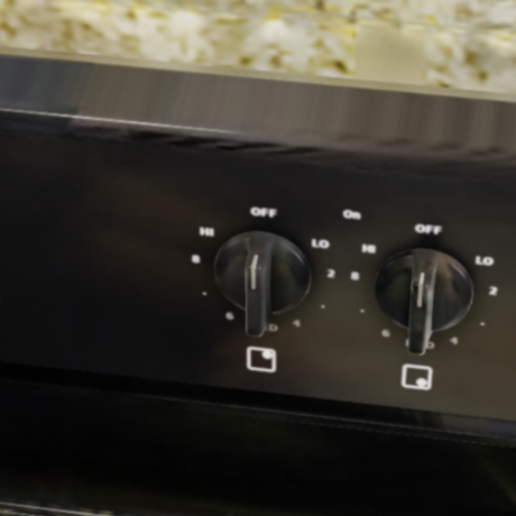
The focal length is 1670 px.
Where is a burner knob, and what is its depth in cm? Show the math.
Position in the image: (405, 287)
Edges: (398, 252), (448, 327)
Span in the image = √((448 - 398)² + (327 - 252)²) = 90 px
True span ≈ 4.2 cm
Depth = focal length × true span / span in the image = 1670 × 4.2 / 90 = 77.9 cm
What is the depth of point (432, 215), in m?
0.718
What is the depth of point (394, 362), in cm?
77.1
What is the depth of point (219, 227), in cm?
74.0
